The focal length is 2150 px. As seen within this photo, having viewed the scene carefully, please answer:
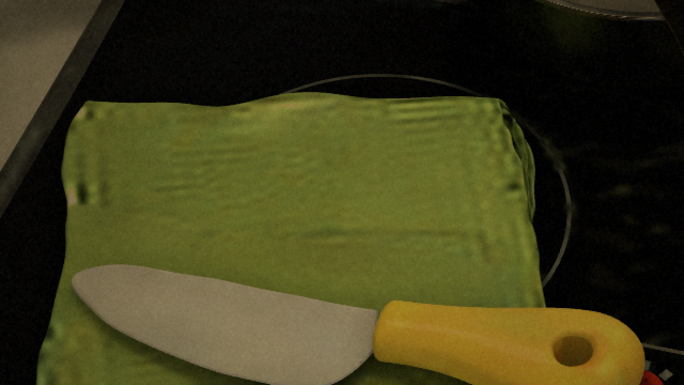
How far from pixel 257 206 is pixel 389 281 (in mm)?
39

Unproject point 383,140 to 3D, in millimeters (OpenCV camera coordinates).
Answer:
(10, -12, 507)

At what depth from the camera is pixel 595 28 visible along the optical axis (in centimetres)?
50.9

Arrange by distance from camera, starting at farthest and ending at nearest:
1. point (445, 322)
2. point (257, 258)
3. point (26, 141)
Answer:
point (26, 141) → point (257, 258) → point (445, 322)

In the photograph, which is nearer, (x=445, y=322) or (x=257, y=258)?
(x=445, y=322)

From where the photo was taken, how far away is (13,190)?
51.3cm

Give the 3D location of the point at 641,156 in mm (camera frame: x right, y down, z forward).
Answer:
(71, -9, 511)

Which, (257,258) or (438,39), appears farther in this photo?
(438,39)

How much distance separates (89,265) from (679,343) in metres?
0.13

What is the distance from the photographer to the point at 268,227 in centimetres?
49.1

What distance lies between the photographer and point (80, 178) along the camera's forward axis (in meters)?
0.50

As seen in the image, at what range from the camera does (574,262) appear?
0.49m

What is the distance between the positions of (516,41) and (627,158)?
1.64 inches

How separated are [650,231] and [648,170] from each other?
0.02 m

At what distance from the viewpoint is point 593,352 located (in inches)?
17.52

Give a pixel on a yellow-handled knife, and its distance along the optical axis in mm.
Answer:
(239, 324), 466 mm

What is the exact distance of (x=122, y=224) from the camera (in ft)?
1.62

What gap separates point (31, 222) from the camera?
0.51m
